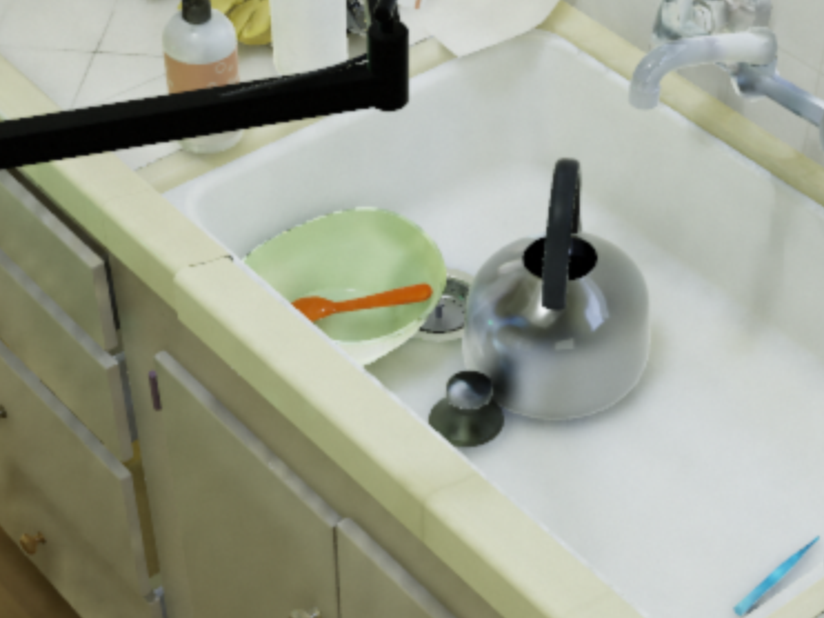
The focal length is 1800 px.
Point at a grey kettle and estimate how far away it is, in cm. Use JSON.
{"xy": [576, 298], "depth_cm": 165.5}
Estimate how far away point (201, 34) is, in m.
1.612
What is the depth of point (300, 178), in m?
1.780
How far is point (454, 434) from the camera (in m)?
1.684
